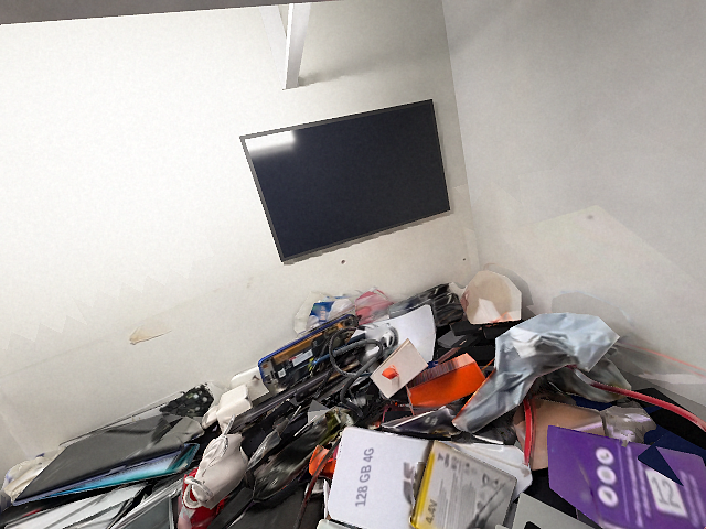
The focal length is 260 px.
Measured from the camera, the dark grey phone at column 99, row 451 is thirty-three centimetres away.
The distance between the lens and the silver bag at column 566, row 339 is twenty-five centimetres.
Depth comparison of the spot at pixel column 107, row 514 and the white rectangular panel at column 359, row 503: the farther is the spot at pixel column 107, row 514.
